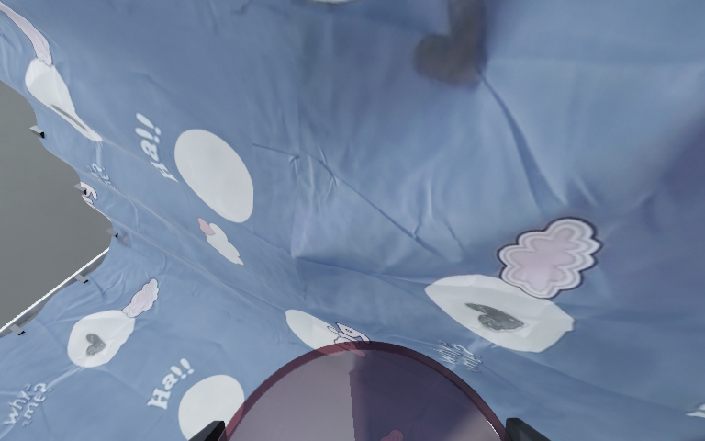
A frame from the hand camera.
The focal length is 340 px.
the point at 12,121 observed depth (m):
1.400
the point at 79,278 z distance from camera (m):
0.820
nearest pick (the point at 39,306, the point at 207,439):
point at 207,439
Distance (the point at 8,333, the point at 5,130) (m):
1.089
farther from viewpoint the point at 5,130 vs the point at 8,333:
point at 5,130
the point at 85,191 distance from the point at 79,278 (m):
0.233
